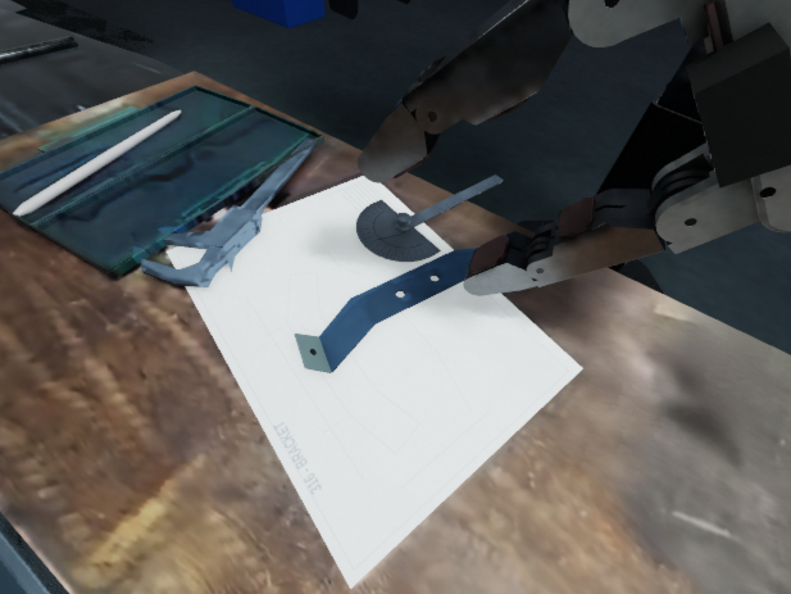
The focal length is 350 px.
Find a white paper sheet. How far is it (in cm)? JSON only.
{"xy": [442, 404], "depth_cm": 25.1}
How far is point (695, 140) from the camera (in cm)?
59.7
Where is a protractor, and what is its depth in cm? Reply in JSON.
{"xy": [377, 229], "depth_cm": 34.3}
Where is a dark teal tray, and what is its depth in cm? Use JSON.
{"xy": [205, 169], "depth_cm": 37.2}
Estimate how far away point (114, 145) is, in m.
0.382
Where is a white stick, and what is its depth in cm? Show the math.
Pixel: (121, 150)
Edges: (16, 214), (180, 111)
Span in pixels = √((180 − 16)² + (214 − 111)²) = 194 px
Physical span ≈ 19.7 cm
Distance = focal length × physical span ÷ span in pixels = 350 × 19.7 ÷ 194 = 35.5 cm
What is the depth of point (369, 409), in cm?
24.4
